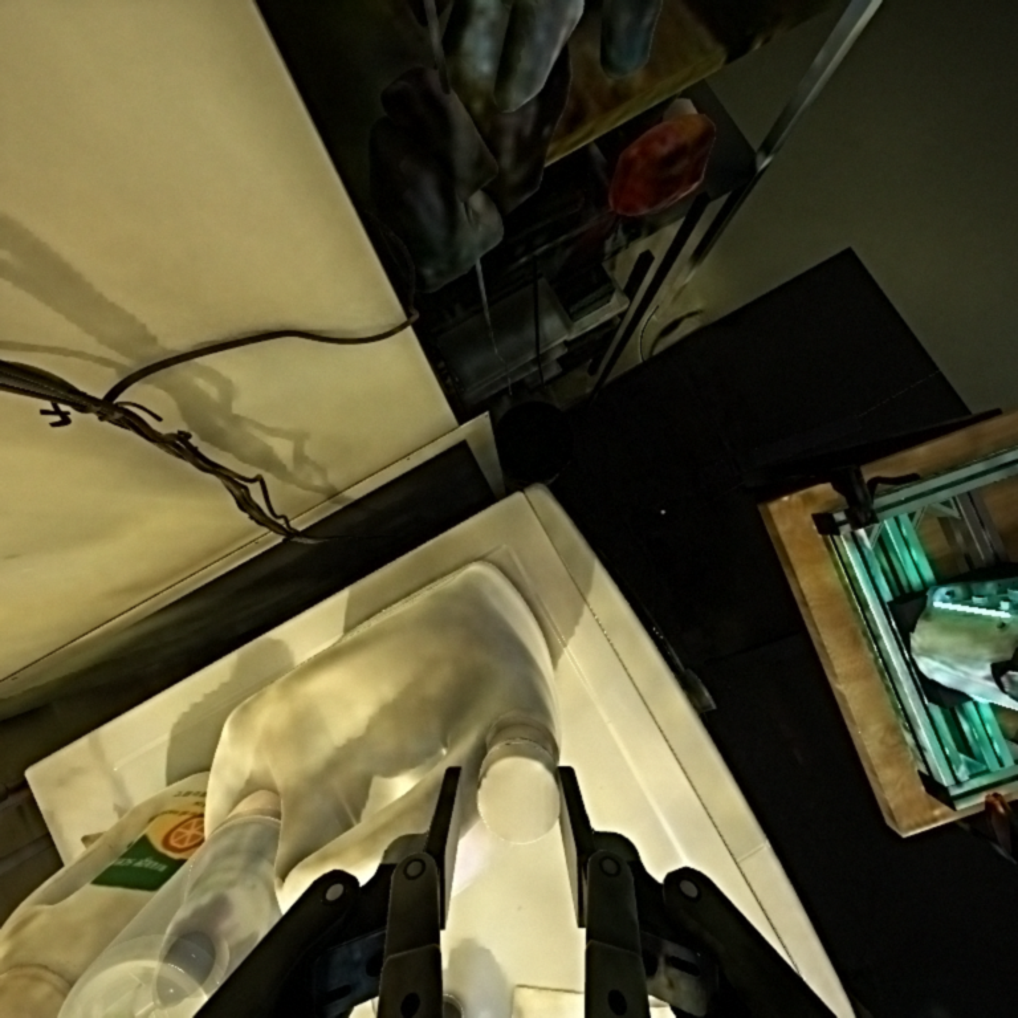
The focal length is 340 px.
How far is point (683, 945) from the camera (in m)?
0.079
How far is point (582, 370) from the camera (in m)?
1.457
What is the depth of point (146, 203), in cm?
11.3
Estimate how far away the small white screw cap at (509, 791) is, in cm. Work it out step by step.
Actual span ≈ 3.2 cm
Edge pixels: (477, 791), (559, 791)
Span in pixels = 559 − 477 = 82 px
Depth = focal length × actual span / span in pixels = 340 × 3.2 / 82 = 13.3 cm
